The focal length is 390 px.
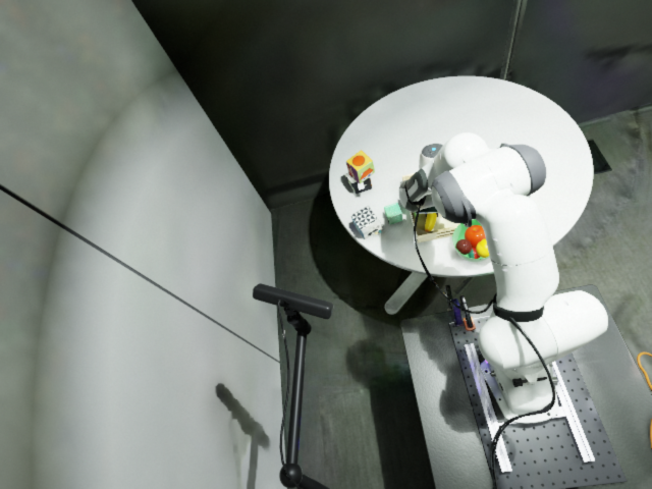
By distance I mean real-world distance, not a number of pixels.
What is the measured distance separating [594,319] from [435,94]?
131.5 cm

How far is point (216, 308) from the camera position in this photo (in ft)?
4.94

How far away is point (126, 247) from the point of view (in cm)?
106.1

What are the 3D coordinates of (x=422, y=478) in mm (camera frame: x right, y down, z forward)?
(424, 1031, 1708)

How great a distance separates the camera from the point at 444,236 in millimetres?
1414

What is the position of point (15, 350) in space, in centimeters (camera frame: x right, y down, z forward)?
(-55.7, 19.1, 69.6)

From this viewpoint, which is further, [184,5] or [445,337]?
[184,5]

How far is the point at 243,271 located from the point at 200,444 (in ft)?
2.75

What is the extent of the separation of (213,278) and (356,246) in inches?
40.45

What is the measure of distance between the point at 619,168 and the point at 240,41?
2.13 meters

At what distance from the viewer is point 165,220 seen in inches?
50.61

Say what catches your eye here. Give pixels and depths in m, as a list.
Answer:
- patterned block (368,227): 1.438 m

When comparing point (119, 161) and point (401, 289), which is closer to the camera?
point (119, 161)

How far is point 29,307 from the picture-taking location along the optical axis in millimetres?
740

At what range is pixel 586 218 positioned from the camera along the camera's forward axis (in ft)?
6.86

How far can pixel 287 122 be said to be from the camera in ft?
6.58

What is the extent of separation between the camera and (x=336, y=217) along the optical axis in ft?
8.11
